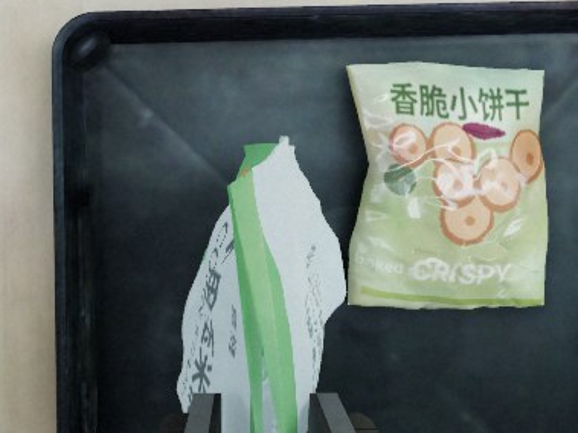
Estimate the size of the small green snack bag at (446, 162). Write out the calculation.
True size ≈ 11.2 cm
Opposite edges: (446, 64), (447, 307)
Size in the image = √((447 − 446)² + (307 − 64)²) = 243 px
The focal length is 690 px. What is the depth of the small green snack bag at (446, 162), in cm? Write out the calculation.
Depth = focal length × true size / size in the image = 690 × 11.2 / 243 = 31.8 cm
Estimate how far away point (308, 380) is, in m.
0.17
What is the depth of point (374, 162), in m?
0.32
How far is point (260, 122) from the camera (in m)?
0.34
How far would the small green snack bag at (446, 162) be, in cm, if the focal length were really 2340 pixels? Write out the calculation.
Depth = focal length × true size / size in the image = 2340 × 11.2 / 243 = 107.9 cm
